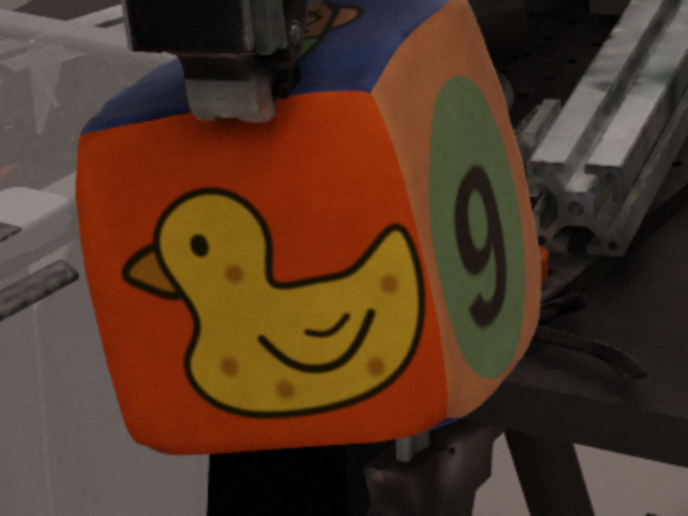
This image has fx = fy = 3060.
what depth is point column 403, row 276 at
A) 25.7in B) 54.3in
A
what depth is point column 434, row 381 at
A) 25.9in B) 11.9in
A
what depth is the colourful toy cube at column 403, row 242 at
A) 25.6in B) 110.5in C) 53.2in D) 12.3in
A
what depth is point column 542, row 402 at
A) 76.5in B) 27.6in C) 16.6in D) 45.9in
D
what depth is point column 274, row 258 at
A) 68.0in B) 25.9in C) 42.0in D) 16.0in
B
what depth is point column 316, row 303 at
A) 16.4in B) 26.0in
B
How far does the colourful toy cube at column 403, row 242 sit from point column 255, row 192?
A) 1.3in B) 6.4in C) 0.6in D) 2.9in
A
